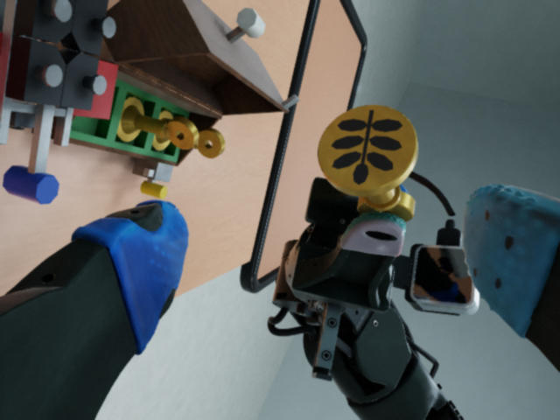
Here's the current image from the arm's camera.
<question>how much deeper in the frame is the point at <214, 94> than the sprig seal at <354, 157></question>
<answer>12.0 inches</answer>
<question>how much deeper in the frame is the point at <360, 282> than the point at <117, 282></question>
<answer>8.2 inches</answer>
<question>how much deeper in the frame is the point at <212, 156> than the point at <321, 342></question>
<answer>6.5 inches</answer>
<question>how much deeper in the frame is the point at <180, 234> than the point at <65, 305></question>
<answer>1.3 inches</answer>
